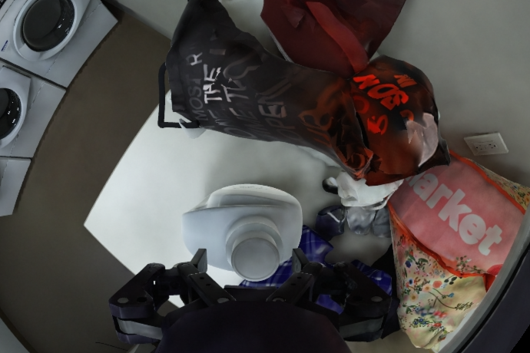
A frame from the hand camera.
(1) Determine the left-right offset of the dark crumpled cloth located at <329, 218> from the fingertips. (in cm) Answer in a sentence.
Solution: Seen from the wrist camera, the dark crumpled cloth located at <329, 218> is offset from the fingertips by 16.8 cm right.
(2) How much up or down, in gripper terms, separates the jaws' aim from the printed shopping bag located at <215, 84>? (in cm) Answer in a sentence.
Solution: Measured in the wrist cam image, the printed shopping bag located at <215, 84>'s vertical distance from the end effector's aim line is 17.9 cm up.
(3) Which horizontal and vertical shift centers the end effector on the point at <269, 164>? (in cm) Answer in a sentence.
Solution: The sideways and vertical offset from the gripper's axis to the point at <269, 164> is 4.5 cm right and 8.6 cm up.
(4) Would the dark crumpled cloth located at <329, 218> remain out ahead of the end effector after it moves 10 cm forward?
Solution: Yes.
(5) How far left or right should I steer the arm to line up with the printed shopping bag located at <215, 84>? (in cm) Answer in a sentence.
Solution: For the fingers to line up with the printed shopping bag located at <215, 84>, the hand should shift 4.1 cm left.
